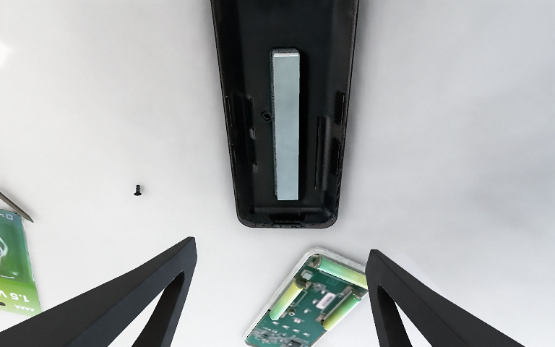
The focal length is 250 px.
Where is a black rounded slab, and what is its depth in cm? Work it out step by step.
Location: (295, 83)
Edge pixels: (224, 114), (347, 114)
Size in the image = 347 − 224 = 123 px
Actual size ≈ 5.9 cm
Distance = focal length × actual size / size in the image = 250 × 5.9 / 123 = 12.0 cm
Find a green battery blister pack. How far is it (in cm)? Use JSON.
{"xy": [15, 300], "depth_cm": 21.0}
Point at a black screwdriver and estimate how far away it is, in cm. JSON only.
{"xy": [18, 209], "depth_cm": 16.3}
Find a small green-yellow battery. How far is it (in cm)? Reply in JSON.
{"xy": [342, 312], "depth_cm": 18.2}
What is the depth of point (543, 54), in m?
0.110
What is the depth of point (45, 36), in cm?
11.8
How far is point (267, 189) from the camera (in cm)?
14.7
